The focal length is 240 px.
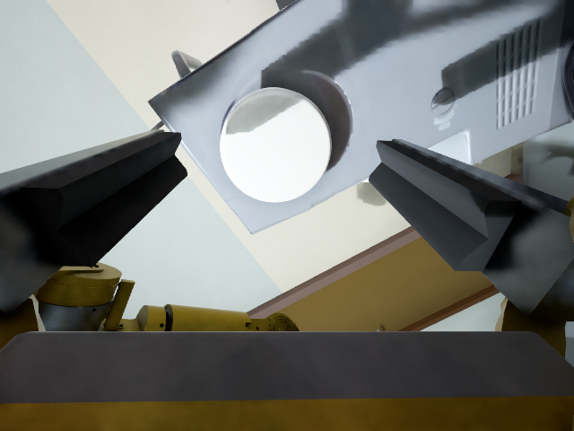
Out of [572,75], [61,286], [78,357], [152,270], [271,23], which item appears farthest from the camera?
[152,270]

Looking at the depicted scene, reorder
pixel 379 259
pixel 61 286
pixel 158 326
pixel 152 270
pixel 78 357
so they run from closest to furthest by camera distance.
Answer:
pixel 78 357 → pixel 61 286 → pixel 158 326 → pixel 152 270 → pixel 379 259

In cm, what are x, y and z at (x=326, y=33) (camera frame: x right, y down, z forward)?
(2.3, -10.7, 13.9)

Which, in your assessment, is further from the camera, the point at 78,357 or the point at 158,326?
the point at 158,326

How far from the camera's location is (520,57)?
0.536 ft

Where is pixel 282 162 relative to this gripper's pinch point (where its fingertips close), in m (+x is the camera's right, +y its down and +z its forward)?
(0.001, 0.002, 0.021)

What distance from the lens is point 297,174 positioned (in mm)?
155

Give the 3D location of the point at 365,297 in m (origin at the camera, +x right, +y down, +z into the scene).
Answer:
(0.479, 0.501, 1.445)

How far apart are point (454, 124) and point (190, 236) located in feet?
3.44

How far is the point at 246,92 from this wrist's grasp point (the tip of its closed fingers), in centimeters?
5.0

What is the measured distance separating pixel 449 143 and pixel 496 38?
0.242ft

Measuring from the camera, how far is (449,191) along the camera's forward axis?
6.4 cm

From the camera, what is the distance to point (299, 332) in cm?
2.1

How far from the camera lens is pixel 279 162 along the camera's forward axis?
0.15 m

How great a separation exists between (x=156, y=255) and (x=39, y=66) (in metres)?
0.73

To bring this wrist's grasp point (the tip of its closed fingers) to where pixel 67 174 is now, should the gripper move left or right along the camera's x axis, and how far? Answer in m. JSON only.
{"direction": "left", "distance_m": 0.046}

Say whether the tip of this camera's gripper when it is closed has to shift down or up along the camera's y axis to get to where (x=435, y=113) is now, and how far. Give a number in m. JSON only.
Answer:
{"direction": "up", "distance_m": 0.039}

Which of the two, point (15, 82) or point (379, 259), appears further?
point (379, 259)

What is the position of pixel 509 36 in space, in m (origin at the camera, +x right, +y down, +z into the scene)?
(0.147, -0.118, 0.156)

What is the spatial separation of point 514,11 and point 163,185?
0.23 meters

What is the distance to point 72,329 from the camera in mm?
237

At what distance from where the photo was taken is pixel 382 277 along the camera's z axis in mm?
1385

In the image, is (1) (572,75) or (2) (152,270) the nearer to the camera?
(1) (572,75)

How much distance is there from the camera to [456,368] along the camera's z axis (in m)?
0.02

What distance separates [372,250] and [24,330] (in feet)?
4.30

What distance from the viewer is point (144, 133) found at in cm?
9.6

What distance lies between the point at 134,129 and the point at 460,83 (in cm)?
94.5
